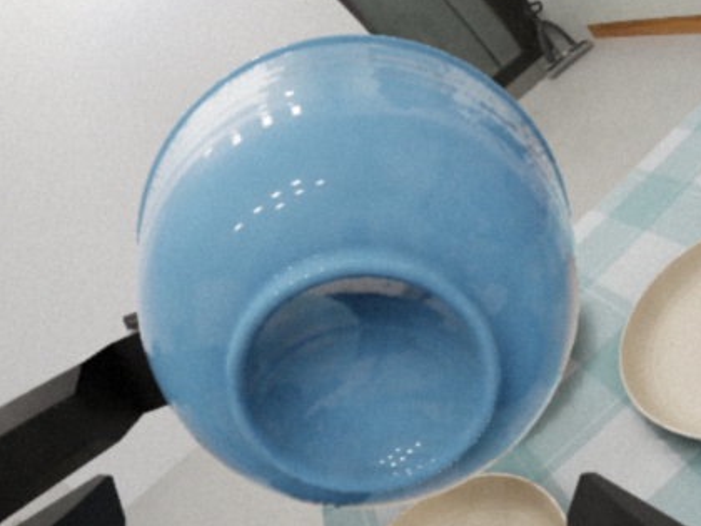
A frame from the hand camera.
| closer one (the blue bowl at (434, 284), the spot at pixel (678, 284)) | blue bowl at (434, 284) |
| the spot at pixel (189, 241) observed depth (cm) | 14.2 |
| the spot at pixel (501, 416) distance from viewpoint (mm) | 152 |
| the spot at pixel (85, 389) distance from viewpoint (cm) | 48.8 |
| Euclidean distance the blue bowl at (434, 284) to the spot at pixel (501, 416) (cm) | 4.9 |
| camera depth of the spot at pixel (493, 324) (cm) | 14.0 |
